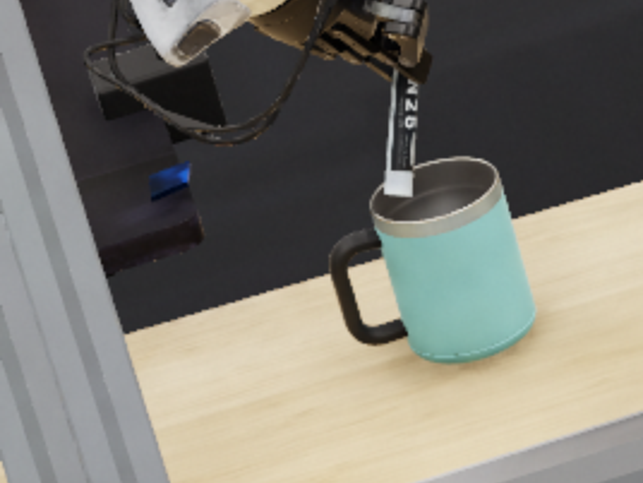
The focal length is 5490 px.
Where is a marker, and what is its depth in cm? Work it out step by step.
Location: (409, 106)
Endpoints: (397, 194), (406, 76)
Apparent size = √((406 - 397)² + (194 - 76)²) = 118 px
Actual size ≈ 7.8 cm
Distance from the camera = focal length · actual size / apparent size = 5490 · 7.8 / 118 = 362.9 cm
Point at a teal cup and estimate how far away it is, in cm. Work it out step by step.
Location: (457, 272)
Endpoints: (336, 294), (518, 243)
Apparent size = √((518 - 336)² + (294 - 243)²) = 189 px
Actual size ≈ 12.6 cm
Distance from the camera = focal length · actual size / apparent size = 5490 · 12.6 / 189 = 366.0 cm
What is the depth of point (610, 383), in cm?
361.9
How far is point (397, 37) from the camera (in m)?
3.553
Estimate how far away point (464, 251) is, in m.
3.648
